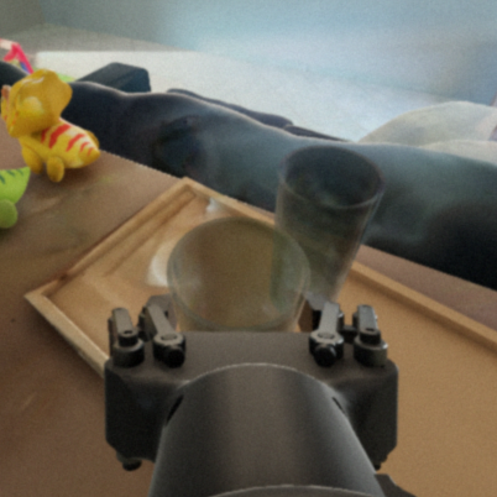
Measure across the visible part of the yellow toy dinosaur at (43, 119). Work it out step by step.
Physical span: about 11.8 cm
Endpoints: (23, 78), (68, 167)
Apparent span = sqrt((68 - 23)^2 + (167 - 78)^2) = 100 px
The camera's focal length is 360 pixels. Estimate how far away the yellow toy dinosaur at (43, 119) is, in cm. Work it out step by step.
Depth = focal length * physical span / apparent span = 360 * 11.8 / 100 = 42.5 cm
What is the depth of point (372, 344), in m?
0.111
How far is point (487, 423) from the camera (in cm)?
25.6
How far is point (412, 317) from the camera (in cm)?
31.9
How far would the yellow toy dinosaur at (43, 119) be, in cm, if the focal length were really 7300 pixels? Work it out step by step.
Depth = focal length * physical span / apparent span = 7300 * 11.8 / 100 = 861.4 cm
